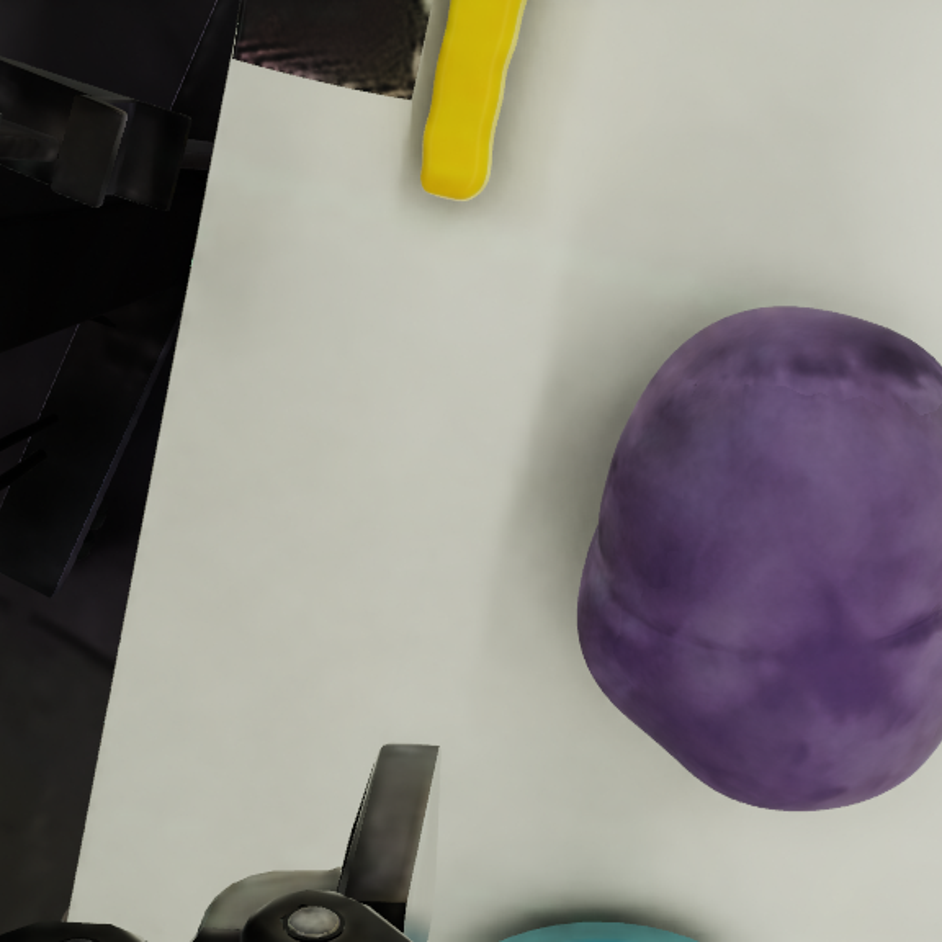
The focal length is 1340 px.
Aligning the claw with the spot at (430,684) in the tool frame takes 53 mm to the left and 27 mm down.
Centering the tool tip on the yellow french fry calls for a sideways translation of 44 mm to the left.
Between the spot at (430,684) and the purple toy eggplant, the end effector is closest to the purple toy eggplant.
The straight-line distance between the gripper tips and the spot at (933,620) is 53 mm.
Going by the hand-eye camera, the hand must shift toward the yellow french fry up.
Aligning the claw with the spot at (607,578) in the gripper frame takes 19 mm to the left and 10 mm up.
